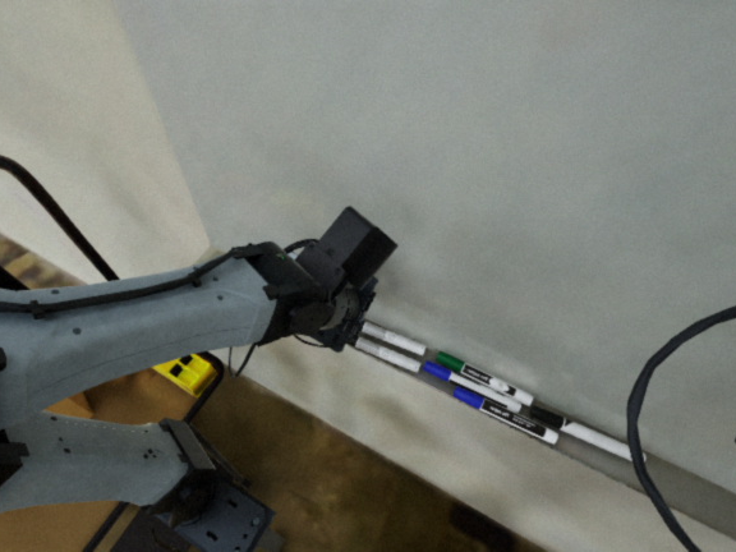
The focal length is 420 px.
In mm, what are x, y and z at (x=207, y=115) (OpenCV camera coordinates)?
(-200, -198, 506)

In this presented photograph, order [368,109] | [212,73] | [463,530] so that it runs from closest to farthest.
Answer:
1. [368,109]
2. [212,73]
3. [463,530]

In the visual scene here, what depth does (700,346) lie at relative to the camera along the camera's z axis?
0.433m

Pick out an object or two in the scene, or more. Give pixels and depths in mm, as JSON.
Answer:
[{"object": "green marker", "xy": [513, 391], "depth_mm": 623}, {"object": "blue marker", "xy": [542, 433], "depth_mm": 593}]

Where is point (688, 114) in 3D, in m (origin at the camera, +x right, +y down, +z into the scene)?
(0.203, -0.104, 0.297)

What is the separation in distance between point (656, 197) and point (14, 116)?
1094 millimetres

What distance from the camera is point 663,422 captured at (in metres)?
0.542

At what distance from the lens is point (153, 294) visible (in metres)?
0.258

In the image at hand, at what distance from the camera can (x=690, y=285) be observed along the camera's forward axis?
0.389m

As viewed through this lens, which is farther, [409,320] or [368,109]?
[409,320]

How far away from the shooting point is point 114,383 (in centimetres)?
68.4

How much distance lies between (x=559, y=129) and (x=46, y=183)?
1.186 m

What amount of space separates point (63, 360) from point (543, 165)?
36.7cm

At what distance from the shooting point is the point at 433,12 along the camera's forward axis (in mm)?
313

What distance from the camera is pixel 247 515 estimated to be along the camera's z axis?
0.507 meters

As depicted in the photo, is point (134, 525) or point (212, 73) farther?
point (134, 525)

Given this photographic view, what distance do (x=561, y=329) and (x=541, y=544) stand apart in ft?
3.312

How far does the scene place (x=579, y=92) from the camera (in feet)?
1.028
